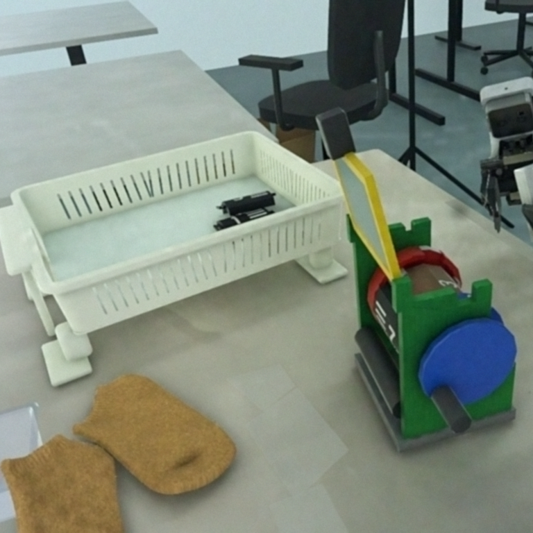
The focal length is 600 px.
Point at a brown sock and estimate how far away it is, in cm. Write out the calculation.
Pixel: (81, 481)
Edges: (11, 497), (115, 479)
Apparent size = sqrt((115 - 11)^2 + (497 - 479)^2) = 106 px
True size: about 7.6 cm
Distance = focal length * true size / apparent size = 600 * 7.6 / 106 = 43.0 cm
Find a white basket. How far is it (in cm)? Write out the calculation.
Pixel: (71, 259)
Edges: (27, 291), (328, 175)
Apparent size = sqrt((328 - 27)^2 + (291 - 175)^2) = 323 px
True size: about 35.5 cm
Distance = focal length * true size / apparent size = 600 * 35.5 / 323 = 65.9 cm
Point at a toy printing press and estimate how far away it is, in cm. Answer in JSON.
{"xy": [455, 330], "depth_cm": 42.9}
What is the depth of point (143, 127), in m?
1.49
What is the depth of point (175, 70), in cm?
199.6
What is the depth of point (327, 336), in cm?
63.0
